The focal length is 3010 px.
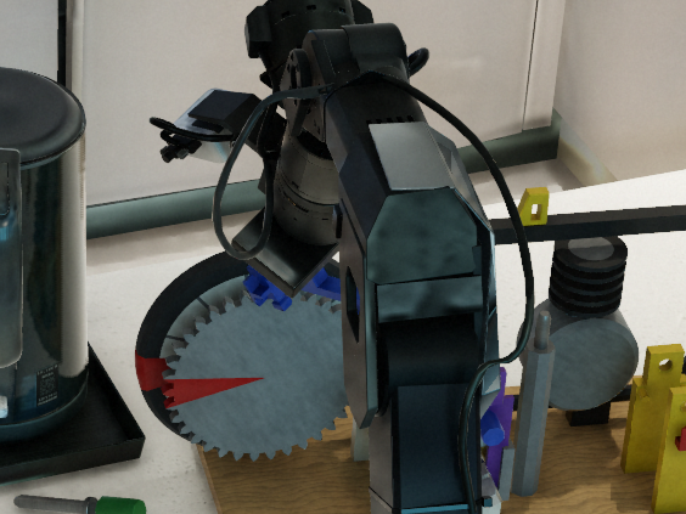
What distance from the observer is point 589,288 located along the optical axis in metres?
2.174

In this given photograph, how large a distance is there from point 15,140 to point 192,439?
249 millimetres

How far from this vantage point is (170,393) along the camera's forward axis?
2123mm

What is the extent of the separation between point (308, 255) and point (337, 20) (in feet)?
0.507

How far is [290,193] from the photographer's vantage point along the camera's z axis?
6.059 feet

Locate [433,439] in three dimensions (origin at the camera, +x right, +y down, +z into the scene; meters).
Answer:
(0.050, 0.100, 1.649)

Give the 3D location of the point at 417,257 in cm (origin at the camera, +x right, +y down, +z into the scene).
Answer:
(4.1, 0.0, 162.9)

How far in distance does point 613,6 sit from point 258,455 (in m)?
1.855

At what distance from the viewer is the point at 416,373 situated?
64.49 inches

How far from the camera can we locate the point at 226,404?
214.0 centimetres

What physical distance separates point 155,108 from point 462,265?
2253 mm

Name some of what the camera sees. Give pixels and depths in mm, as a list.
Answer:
- black kettle tray [107,440]: 2227 mm

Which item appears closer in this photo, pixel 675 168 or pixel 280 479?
pixel 280 479

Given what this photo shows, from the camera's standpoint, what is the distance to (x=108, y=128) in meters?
3.851

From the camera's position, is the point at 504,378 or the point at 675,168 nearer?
the point at 504,378

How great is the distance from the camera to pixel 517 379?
7.653ft

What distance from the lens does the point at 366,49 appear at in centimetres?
173.6

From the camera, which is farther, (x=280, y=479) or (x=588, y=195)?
(x=588, y=195)
